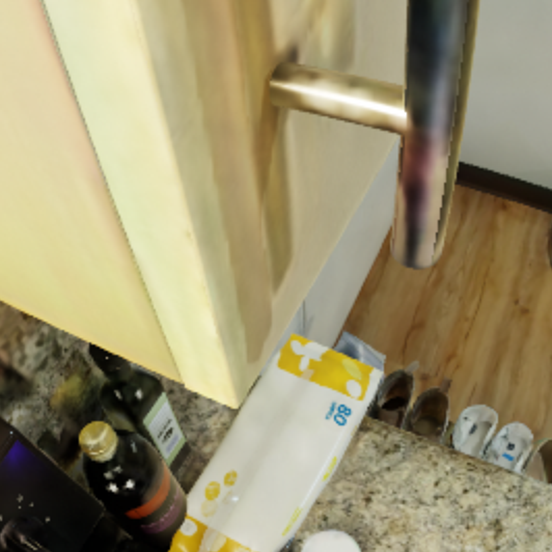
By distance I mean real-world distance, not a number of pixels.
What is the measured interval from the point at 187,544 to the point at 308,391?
0.790ft

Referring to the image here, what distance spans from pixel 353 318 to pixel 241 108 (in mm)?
1821

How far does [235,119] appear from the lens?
109 mm

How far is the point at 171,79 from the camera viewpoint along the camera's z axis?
8.7 cm

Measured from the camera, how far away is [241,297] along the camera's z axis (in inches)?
5.49

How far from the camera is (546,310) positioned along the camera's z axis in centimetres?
186.8

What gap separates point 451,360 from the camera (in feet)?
5.85

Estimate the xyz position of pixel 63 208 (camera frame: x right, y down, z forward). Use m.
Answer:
(-0.045, -0.015, 0.123)

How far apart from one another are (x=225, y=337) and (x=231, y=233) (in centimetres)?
2.7

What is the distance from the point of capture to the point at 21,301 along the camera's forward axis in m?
0.18

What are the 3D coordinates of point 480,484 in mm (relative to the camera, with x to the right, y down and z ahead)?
(262, 260, 708)

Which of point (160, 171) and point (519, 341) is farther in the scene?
point (519, 341)

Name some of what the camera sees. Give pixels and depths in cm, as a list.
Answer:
- dark bottle (158, 503): 58.6 cm

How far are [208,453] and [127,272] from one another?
675 mm

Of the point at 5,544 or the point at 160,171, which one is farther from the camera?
the point at 5,544

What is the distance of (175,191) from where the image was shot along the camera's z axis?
0.10 m

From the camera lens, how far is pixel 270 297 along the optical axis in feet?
0.52
